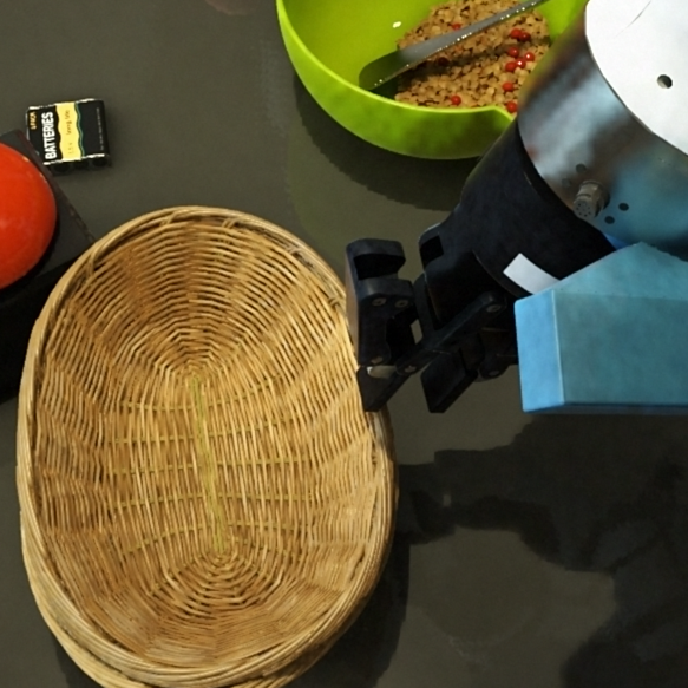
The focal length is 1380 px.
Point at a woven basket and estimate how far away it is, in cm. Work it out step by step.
Pixel: (203, 505)
Endpoints: (16, 448), (392, 448)
Apparent size = 392 - 16 = 376 px
Real size: about 16.3 cm
Distance from the camera = focal length * real size / apparent size = 1380 * 16.3 / 376 = 59.8 cm
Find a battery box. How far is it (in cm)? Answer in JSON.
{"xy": [56, 131], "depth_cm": 79.3}
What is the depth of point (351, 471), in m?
0.630
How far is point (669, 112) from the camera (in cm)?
43.6
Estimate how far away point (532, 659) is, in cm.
64.0
